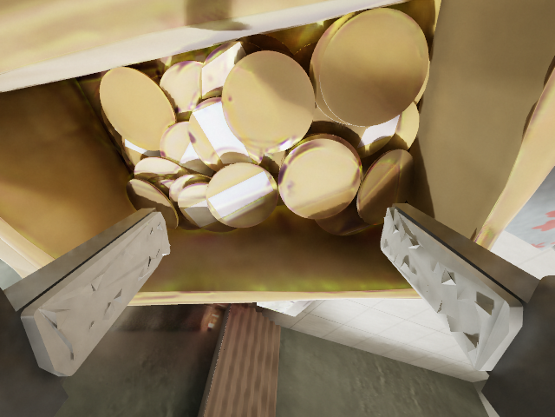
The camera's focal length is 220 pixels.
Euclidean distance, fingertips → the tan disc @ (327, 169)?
9.3 cm in a straight line.
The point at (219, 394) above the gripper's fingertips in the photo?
No.
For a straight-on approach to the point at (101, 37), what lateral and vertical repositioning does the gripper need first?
Shift it 5.3 cm to the left and 5.6 cm up.
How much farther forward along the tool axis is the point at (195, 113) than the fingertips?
Estimated 10.2 cm.
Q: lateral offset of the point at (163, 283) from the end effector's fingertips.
It's 8.8 cm to the left.
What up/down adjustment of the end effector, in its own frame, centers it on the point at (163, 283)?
For the arm to point straight at the point at (163, 283), its up/down shift in gripper coordinates is 8.7 cm down.
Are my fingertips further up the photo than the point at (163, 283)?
Yes.
